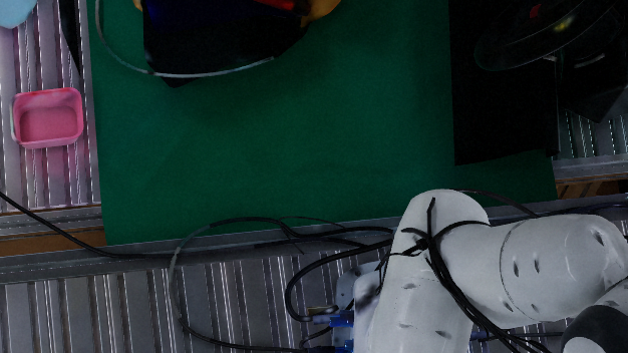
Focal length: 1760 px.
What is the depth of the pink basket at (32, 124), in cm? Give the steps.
True size: about 10.2 cm
Edges: (10, 123), (83, 114)
Size in the image = sqrt((83 - 10)^2 + (123 - 114)^2) = 74 px
Distance = focal length * true size / size in the image = 1760 * 10.2 / 74 = 242.6 cm
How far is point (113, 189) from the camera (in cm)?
247.1
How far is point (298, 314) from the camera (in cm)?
238.0
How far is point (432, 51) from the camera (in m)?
2.54
